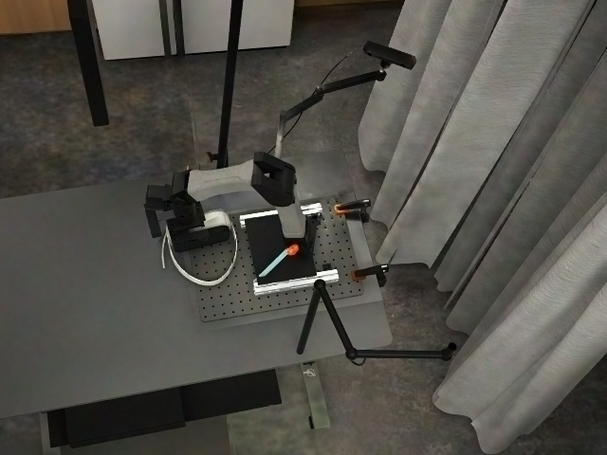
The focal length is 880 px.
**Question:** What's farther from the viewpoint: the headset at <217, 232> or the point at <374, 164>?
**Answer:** The point at <374, 164>.

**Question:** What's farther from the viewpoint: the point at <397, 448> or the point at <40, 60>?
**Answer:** The point at <40, 60>.

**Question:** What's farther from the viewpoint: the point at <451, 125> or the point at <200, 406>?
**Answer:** The point at <200, 406>.

